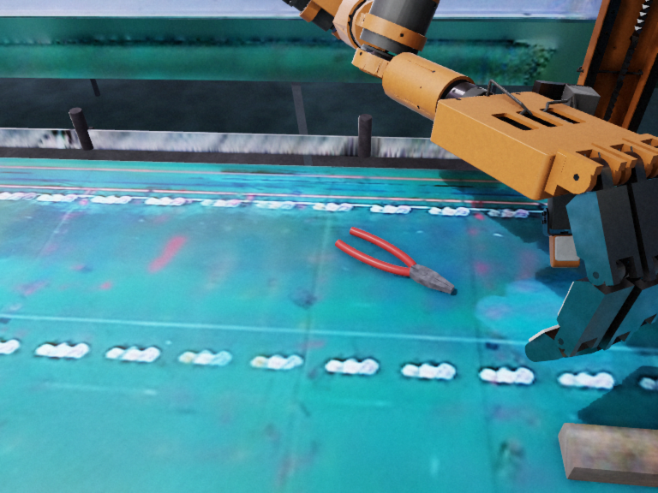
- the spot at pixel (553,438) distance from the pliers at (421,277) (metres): 0.215
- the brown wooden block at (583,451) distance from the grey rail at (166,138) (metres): 0.711
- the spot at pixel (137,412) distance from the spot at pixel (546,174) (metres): 0.419
